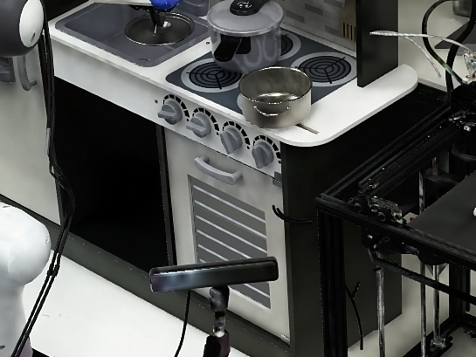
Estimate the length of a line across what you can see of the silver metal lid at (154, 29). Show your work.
Real size ≈ 12.0 cm
Edges: (124, 32), (195, 26)
Size in pixels = √((195 − 124)² + (32 − 26)²) = 71 px
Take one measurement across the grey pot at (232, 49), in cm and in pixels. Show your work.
Real size ≈ 11.7 cm
Edges: (212, 50), (281, 48)
Size in pixels = √((281 − 212)² + (50 − 48)²) = 69 px
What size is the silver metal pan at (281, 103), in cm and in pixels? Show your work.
Real size ≈ 11.3 cm
Edges: (241, 97), (310, 97)
Size in pixels = 310 − 241 = 69 px
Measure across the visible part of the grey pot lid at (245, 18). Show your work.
Real size ≈ 13.0 cm
Edges: (206, 18), (283, 18)
Size in pixels = 283 − 206 = 77 px
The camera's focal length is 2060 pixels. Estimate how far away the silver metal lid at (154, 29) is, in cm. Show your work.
Depth = focal length × real size ÷ size in pixels = 2060 × 12.0 ÷ 71 = 348.2 cm
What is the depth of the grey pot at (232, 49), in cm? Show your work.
Depth = focal length × real size ÷ size in pixels = 2060 × 11.7 ÷ 69 = 349.3 cm
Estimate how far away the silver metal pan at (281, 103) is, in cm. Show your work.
Depth = focal length × real size ÷ size in pixels = 2060 × 11.3 ÷ 69 = 337.4 cm
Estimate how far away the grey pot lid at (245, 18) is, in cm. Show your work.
Depth = focal length × real size ÷ size in pixels = 2060 × 13.0 ÷ 77 = 347.8 cm
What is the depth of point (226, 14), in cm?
346.3
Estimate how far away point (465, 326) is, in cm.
369.9
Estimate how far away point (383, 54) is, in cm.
342.9
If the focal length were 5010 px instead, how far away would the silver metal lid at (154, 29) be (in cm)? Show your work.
Depth = focal length × real size ÷ size in pixels = 5010 × 12.0 ÷ 71 = 846.8 cm
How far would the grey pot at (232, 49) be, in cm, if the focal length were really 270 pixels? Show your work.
Depth = focal length × real size ÷ size in pixels = 270 × 11.7 ÷ 69 = 45.8 cm
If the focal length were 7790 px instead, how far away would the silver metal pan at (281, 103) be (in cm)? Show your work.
Depth = focal length × real size ÷ size in pixels = 7790 × 11.3 ÷ 69 = 1275.8 cm
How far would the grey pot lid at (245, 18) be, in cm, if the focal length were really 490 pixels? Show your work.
Depth = focal length × real size ÷ size in pixels = 490 × 13.0 ÷ 77 = 82.7 cm
